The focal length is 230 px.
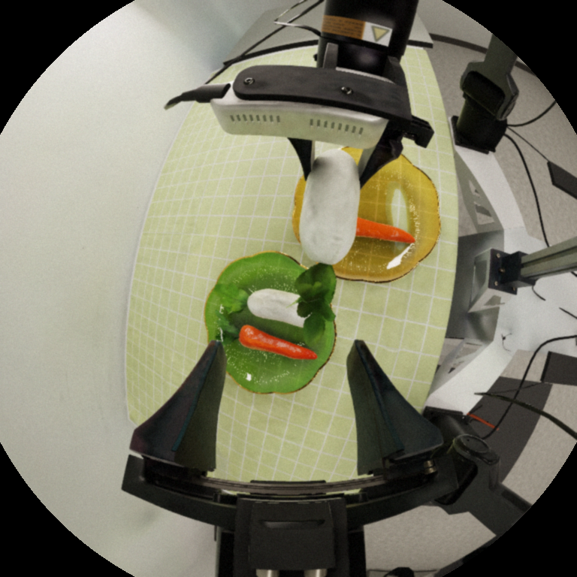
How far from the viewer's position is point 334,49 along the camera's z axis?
0.07 meters

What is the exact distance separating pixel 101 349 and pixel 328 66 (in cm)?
77.5

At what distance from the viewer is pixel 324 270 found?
201mm

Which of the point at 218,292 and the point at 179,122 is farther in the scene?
the point at 179,122

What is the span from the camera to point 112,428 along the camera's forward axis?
19.95 inches

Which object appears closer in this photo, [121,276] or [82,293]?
[82,293]

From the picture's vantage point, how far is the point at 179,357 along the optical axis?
0.48m

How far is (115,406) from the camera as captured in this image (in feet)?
1.74

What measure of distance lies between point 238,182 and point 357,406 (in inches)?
18.98

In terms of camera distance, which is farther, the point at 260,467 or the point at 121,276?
the point at 121,276

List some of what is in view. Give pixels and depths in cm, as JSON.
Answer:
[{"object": "orange carrot", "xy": [285, 347], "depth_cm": 36.6}, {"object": "white radish", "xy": [320, 212], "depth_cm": 18.0}]

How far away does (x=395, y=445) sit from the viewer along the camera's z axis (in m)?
0.06

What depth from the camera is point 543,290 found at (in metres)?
0.28

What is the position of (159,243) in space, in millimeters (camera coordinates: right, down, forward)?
(-348, -121, 532)

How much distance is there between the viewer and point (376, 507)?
0.04 metres

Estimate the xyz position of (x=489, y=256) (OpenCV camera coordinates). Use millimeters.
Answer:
(357, -57, 285)

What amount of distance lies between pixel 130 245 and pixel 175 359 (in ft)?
1.21

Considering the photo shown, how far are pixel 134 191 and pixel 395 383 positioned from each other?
80.1 centimetres
